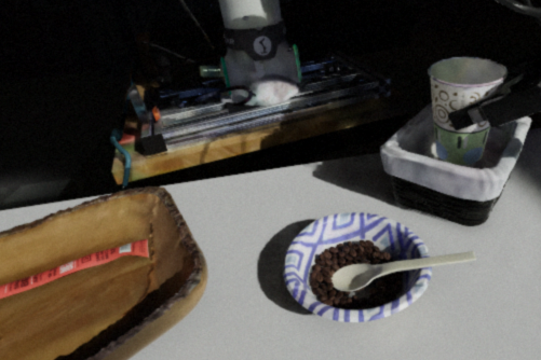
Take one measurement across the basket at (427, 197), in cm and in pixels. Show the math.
Actual size ≈ 12.3 cm
Opposite edges: (394, 196), (492, 208)
Apparent size = sqrt((492 - 394)^2 + (208 - 196)^2) = 99 px
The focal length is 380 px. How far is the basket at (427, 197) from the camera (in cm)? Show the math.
Depth = focal length * actual size / apparent size = 380 * 12.3 / 99 = 47.2 cm
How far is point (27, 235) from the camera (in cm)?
45.2
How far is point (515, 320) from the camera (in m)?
0.356
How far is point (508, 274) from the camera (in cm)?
40.3
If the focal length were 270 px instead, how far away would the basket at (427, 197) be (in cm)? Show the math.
Depth = focal length * actual size / apparent size = 270 * 12.3 / 99 = 33.5 cm
